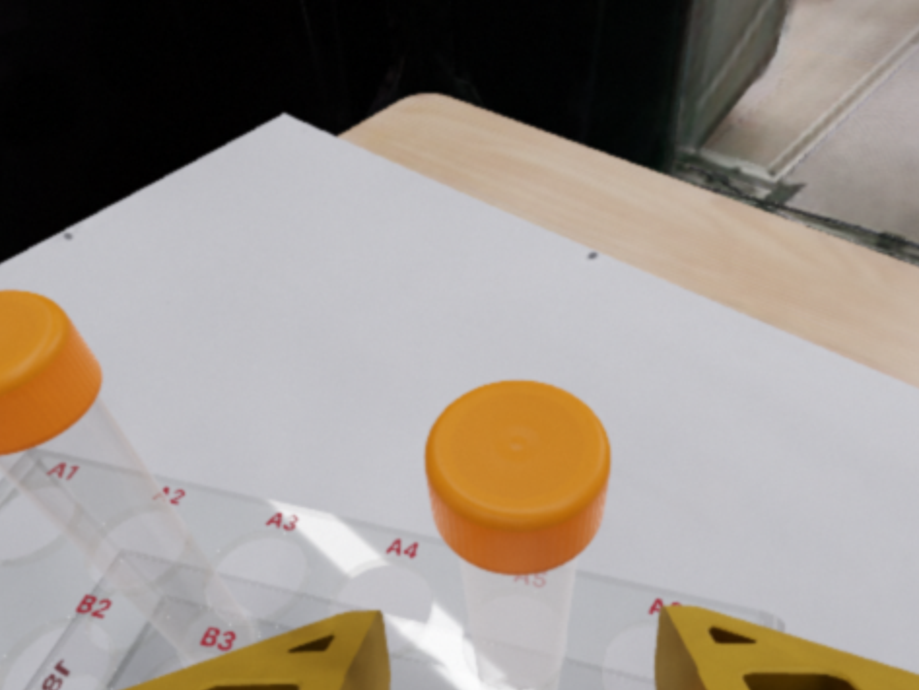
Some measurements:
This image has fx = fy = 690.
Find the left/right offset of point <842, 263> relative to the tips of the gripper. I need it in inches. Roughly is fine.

Right by 6 in

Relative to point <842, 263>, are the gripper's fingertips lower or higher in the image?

Lower

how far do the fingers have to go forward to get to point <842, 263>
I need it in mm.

Approx. 250 mm

